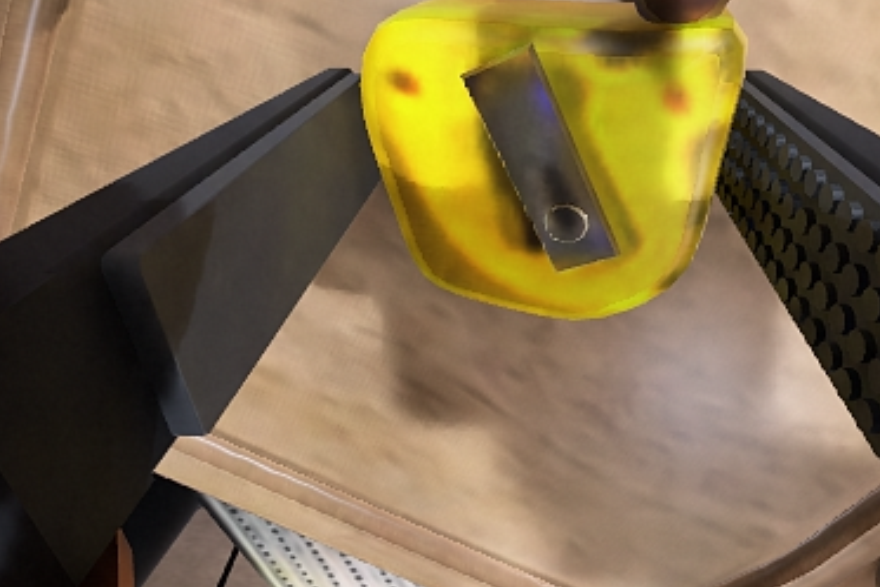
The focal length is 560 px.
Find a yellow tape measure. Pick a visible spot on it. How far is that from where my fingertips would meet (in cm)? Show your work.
Where the fingertips would meet: at (542, 117), depth ≈ 10.8 cm
Yellow tape measure: at (501, 109), depth ≈ 8.1 cm
Forward = object depth − fingertip depth = 8.1 − 10.8 = -2.7 cm
Right of the fingertips ≈ -0.7 cm
Down from the fingertips ≈ 0.4 cm
Distance = √(forward² + right² + down²) = √((-2.7)² + (-0.7)² + 0.4²) = 2.8 cm
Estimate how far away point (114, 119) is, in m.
0.122
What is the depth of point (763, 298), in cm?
13.0
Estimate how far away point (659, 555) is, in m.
0.159
